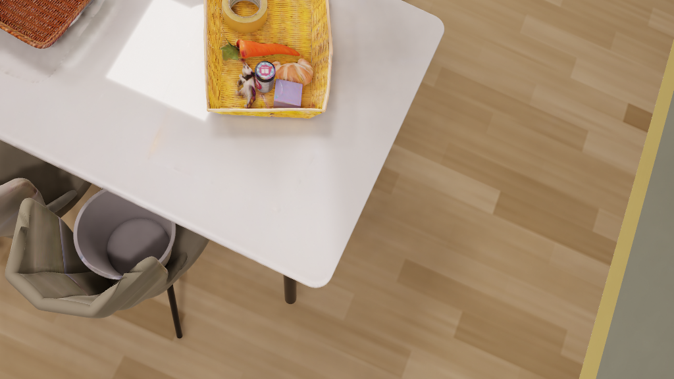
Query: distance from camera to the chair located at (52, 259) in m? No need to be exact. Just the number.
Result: 1.5
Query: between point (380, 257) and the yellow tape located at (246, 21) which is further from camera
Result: point (380, 257)
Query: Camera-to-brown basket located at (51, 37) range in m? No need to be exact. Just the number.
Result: 1.5
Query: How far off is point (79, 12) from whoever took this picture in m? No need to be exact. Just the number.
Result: 1.5
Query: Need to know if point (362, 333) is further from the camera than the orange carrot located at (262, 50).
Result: yep
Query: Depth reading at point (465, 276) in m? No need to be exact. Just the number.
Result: 2.3
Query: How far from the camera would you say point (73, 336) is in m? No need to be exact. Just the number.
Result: 2.1
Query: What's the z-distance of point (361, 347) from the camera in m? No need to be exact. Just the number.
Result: 2.2
